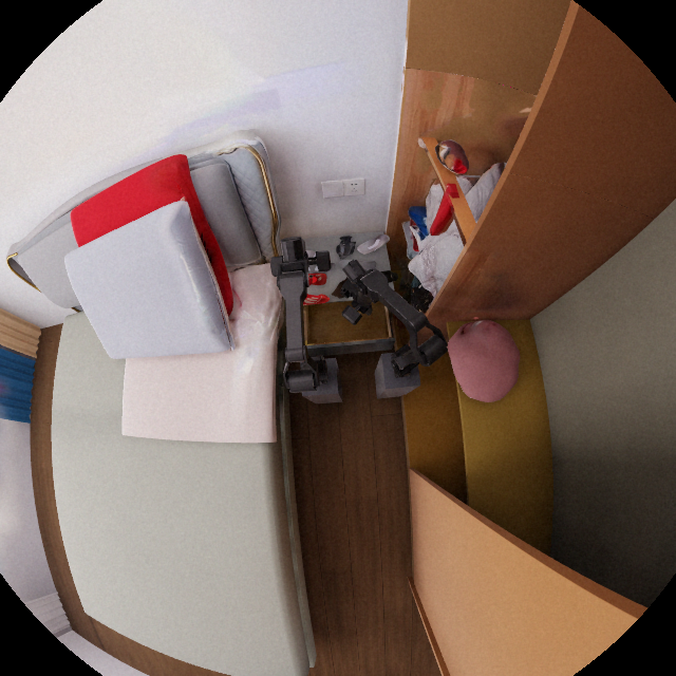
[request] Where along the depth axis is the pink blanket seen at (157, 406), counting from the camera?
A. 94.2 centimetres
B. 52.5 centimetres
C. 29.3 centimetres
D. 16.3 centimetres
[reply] A
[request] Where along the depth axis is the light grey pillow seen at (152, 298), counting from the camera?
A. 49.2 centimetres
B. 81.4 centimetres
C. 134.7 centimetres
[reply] B
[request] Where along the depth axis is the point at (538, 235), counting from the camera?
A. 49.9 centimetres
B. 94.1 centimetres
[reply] A
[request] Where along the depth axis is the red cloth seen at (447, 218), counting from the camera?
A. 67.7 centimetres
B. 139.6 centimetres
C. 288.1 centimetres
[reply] A
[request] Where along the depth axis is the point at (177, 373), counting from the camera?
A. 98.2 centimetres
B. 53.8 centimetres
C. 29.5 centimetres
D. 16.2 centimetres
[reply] A
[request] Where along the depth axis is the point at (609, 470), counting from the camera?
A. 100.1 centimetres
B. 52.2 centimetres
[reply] B
